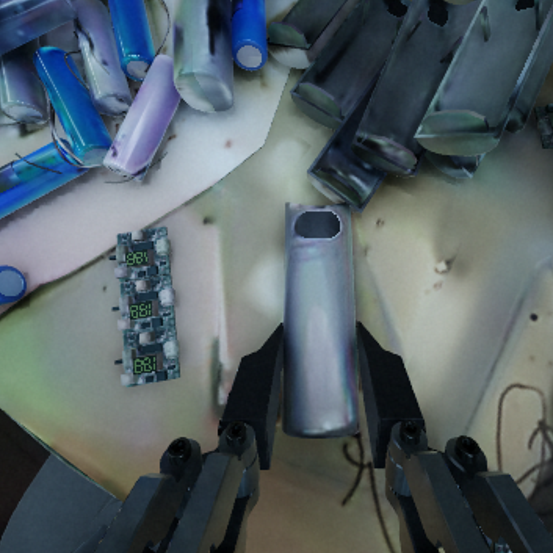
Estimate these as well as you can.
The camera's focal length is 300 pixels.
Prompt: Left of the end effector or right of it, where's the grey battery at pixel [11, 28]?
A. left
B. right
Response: A

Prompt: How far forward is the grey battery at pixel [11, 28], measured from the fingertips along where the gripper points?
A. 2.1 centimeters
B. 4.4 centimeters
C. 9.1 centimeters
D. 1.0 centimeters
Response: B

